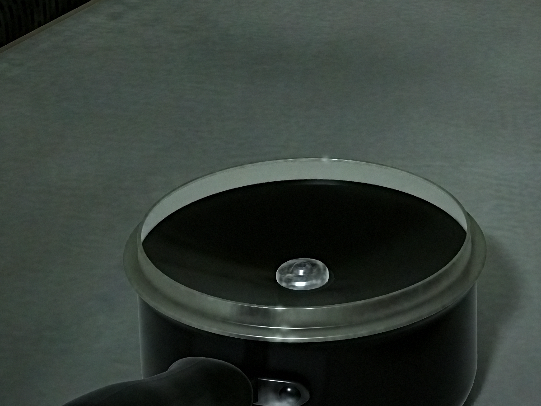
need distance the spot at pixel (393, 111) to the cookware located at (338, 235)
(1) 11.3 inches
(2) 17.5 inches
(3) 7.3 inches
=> 1
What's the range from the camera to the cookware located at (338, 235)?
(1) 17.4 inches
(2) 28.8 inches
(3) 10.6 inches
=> 2
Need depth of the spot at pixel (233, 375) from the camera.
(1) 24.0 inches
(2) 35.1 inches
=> 1
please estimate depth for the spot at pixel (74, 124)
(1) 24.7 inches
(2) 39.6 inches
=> 2
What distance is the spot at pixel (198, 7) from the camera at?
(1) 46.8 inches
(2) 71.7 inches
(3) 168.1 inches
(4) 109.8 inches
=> 1
